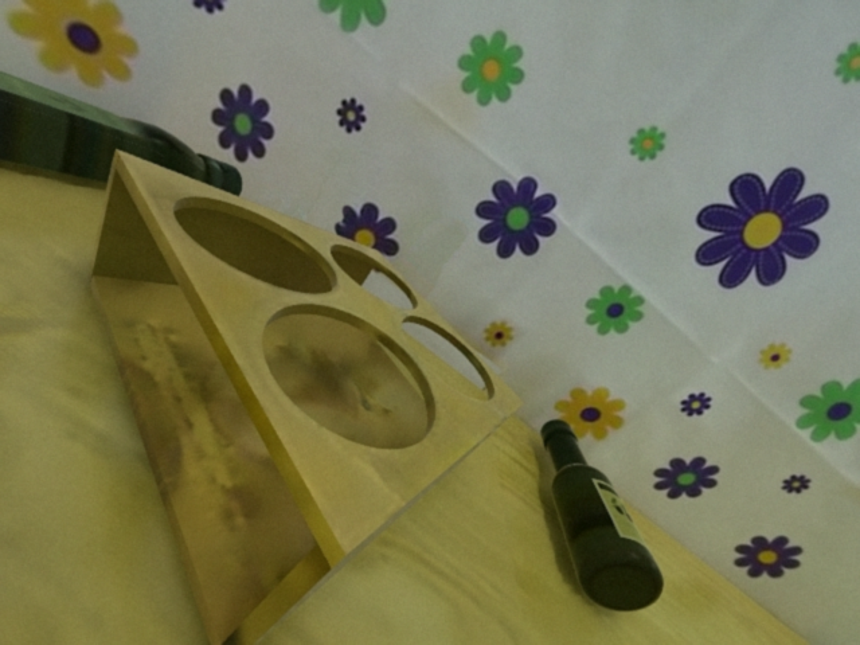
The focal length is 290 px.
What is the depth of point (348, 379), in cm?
19.2
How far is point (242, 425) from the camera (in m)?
0.12
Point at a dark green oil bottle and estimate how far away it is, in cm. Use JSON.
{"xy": [608, 570], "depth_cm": 17.1}
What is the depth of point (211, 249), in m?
0.16
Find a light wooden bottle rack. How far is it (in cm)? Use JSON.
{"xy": [196, 265], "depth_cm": 9.5}
